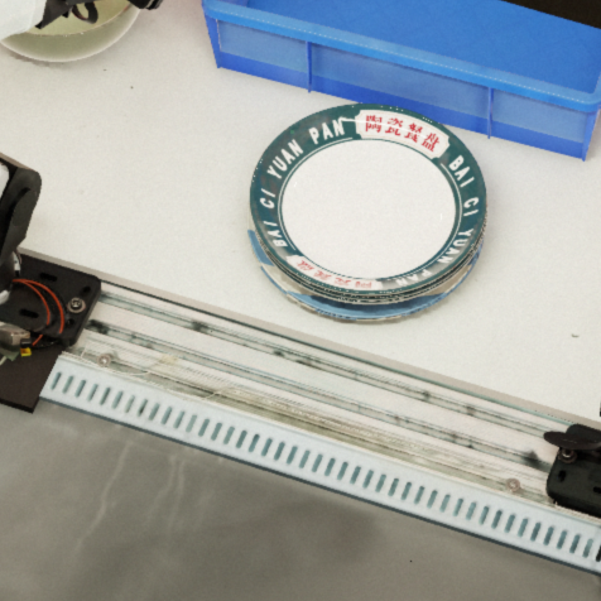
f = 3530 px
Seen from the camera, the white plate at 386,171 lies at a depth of 9.8 feet.
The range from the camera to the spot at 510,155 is 10.0 feet.
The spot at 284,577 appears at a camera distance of 9.2 feet.
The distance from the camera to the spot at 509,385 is 9.5 feet.
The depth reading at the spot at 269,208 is 9.7 feet.
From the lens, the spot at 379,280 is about 9.6 feet away.
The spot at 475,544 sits 9.3 feet from the camera.
